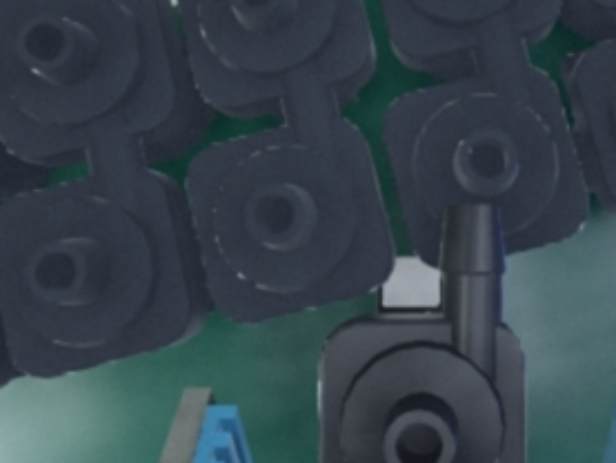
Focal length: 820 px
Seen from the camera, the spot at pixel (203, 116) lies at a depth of 0.230 metres.
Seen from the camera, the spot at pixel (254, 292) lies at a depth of 0.181 metres.
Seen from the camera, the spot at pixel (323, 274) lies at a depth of 0.175 metres.
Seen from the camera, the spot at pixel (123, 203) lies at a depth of 0.185 metres.
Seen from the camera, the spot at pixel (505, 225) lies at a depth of 0.169 metres.
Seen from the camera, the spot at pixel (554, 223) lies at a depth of 0.171 metres.
